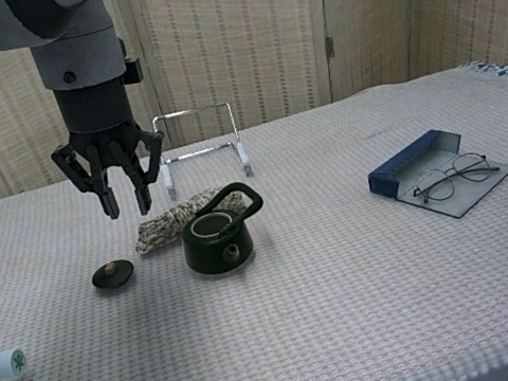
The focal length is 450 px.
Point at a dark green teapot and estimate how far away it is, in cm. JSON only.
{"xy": [206, 242], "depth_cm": 57.4}
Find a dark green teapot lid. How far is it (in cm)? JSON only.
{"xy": [122, 271], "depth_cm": 62.5}
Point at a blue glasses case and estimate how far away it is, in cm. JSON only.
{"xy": [404, 168], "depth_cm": 72.4}
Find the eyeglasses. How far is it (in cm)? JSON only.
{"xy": [439, 191], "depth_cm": 63.8}
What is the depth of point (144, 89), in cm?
112.3
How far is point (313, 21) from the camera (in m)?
1.032
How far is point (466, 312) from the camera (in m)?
0.464
